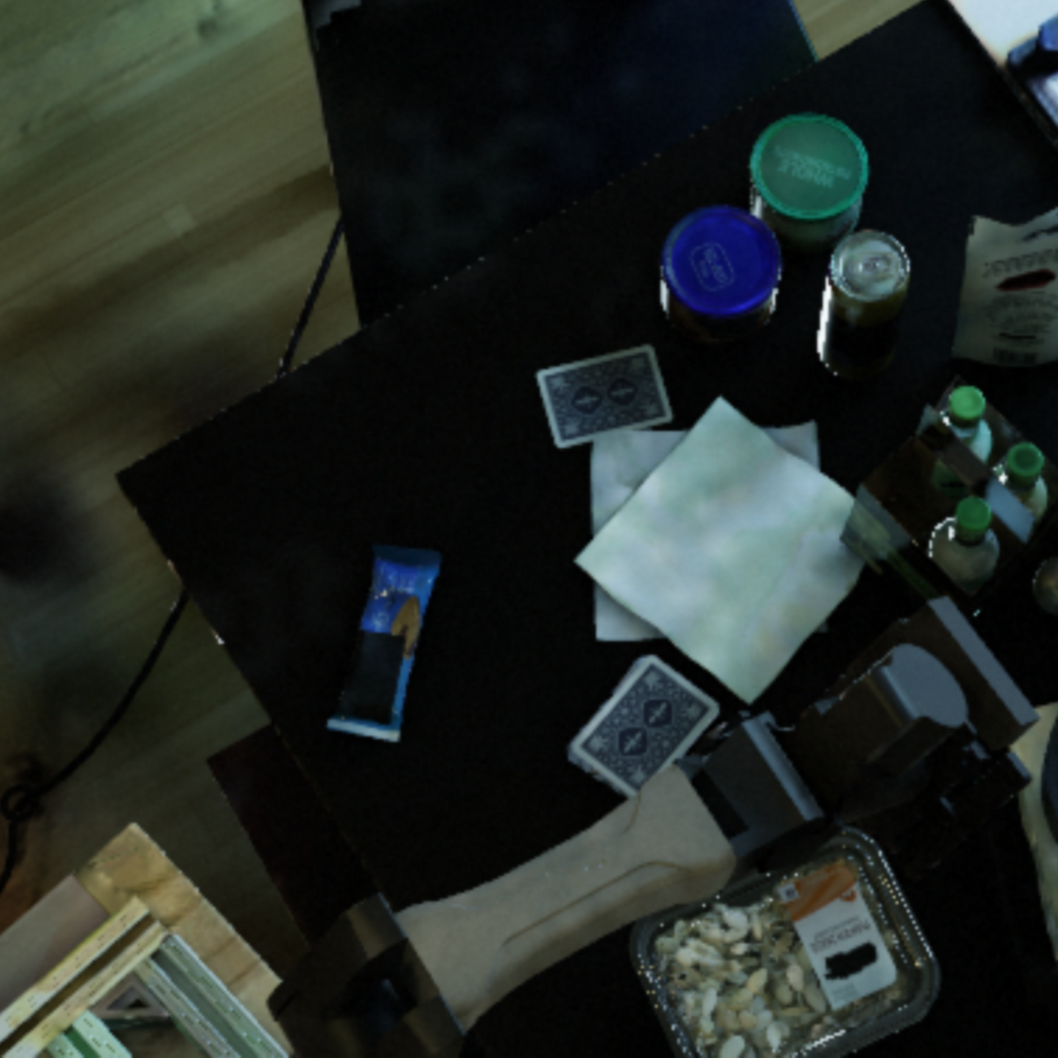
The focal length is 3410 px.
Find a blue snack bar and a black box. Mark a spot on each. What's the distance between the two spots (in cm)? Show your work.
Blue snack bar: pixel (379, 619), depth ≈ 241.4 cm
Black box: pixel (997, 832), depth ≈ 234.6 cm
Offset across the image ≈ 45.5 cm
Depth offset = 241.4 − 234.6 = 6.8 cm
Straight-line distance = √(offset across the image² + depth offset²) = √(45.5² + 6.8²) = 46.0 cm
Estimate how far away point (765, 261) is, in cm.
247.7
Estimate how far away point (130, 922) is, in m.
2.253
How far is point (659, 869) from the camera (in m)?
1.833
